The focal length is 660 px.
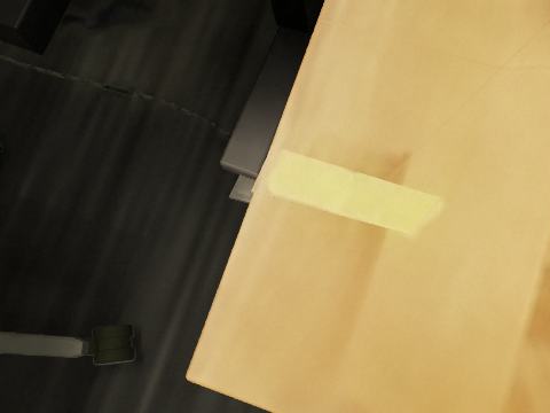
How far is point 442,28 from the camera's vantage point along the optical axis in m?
0.355

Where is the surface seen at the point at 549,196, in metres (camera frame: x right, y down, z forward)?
(0.137, -0.005, 0.327)

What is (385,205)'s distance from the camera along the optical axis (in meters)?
0.336

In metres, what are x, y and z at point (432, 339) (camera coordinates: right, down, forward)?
(0.076, 0.064, 0.319)

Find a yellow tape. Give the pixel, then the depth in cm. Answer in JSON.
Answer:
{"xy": [376, 195], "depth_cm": 33.8}

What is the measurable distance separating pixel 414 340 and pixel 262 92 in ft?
2.516

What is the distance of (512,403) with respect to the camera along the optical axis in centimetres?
30.7

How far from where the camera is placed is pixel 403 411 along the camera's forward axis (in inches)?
12.30

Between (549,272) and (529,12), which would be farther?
(529,12)

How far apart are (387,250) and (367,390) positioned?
2.71 inches

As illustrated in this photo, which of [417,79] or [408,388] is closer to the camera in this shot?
[408,388]

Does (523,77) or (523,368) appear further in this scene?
(523,77)

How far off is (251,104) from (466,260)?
74.9cm

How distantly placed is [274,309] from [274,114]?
72.6 cm

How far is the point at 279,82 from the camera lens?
1.042 m

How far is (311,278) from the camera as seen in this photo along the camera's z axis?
1.092 ft

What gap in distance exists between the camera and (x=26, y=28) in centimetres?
113.4

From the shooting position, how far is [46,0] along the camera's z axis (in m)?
1.156
